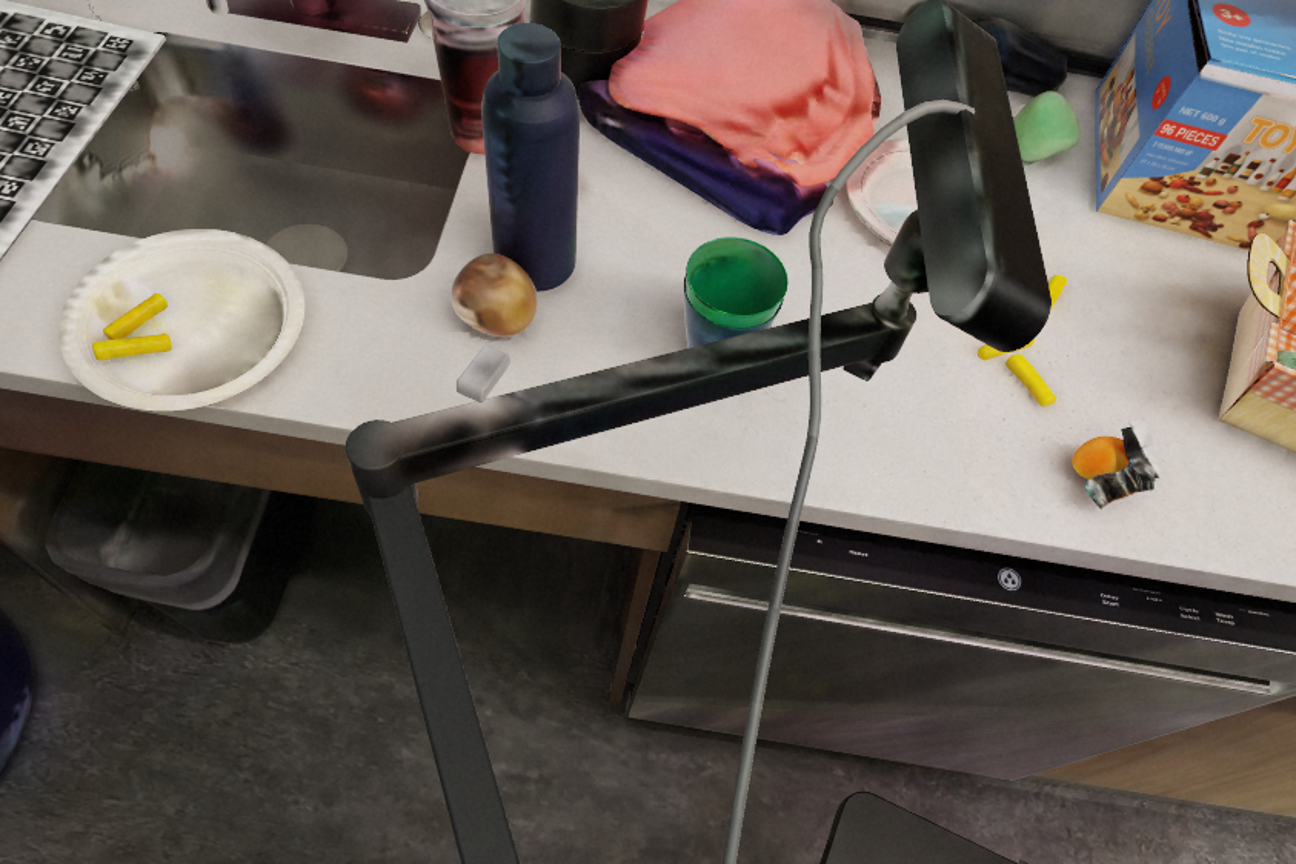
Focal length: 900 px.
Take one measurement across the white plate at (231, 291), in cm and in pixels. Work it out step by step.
Physical size ~ 18.0 cm
Edges: (60, 319), (302, 319)
Size in the image = 302 - 60 = 242 px
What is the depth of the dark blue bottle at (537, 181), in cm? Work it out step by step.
Physical size ~ 7.0 cm
Edges: (487, 181), (577, 181)
Size in the image = 577 - 487 = 90 px
Distance = focal length * physical size / size in the image = 900 * 7.0 / 90 = 70.0 cm
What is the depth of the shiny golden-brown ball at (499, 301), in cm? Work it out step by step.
Physical size ~ 7.0 cm
Edges: (464, 266), (527, 328)
Size in the image = sqrt((527 - 464)**2 + (328 - 266)**2) = 88 px
Distance = focal length * physical size / size in the image = 900 * 7.0 / 88 = 71.6 cm
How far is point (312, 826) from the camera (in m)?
1.341
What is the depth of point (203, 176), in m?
1.012
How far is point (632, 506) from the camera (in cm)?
78.9
